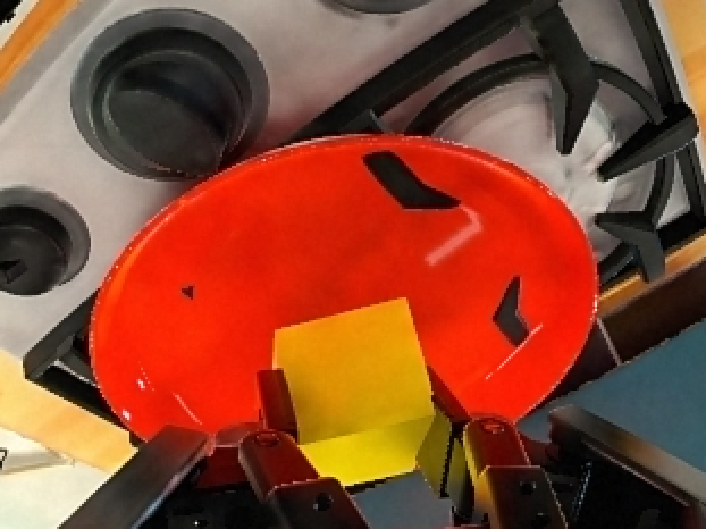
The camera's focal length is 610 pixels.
Query: How far back from the lens is pixel (698, 446)? [centimeters] Reply in plain English.
Result: That's 20.8 centimeters.
Query: From where this photo was taken, how far away is pixel (103, 128)? [centimeters] Reply in plain English.
Result: Roughly 16.4 centimeters from the viewpoint.
Query: depth of pixel (173, 407)
[centimeters] Reply in plain English.
Result: That's 23.9 centimeters.
